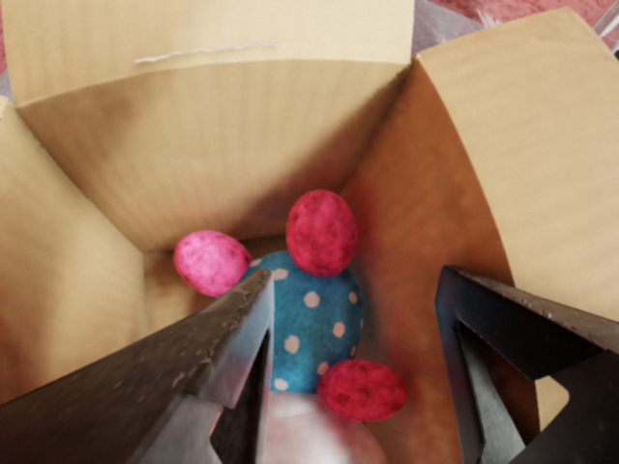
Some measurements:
Prompt: Depth estimate for the spot at (113, 123), please. (Unit: centimetres)
Response: 8.4 centimetres

Prompt: Is the closest approach of the TCP's axis to the spot at (372, 102) within 2 centimetres?
Response: no

Prompt: Determine whether the gripper is lined up with the spot at (113, 123) to a tolerance of 4.2 centimetres.
Response: no

Prompt: What side-to-side motion aligns the claw with the spot at (495, 87), in centimetres?
Response: 3.9 centimetres right

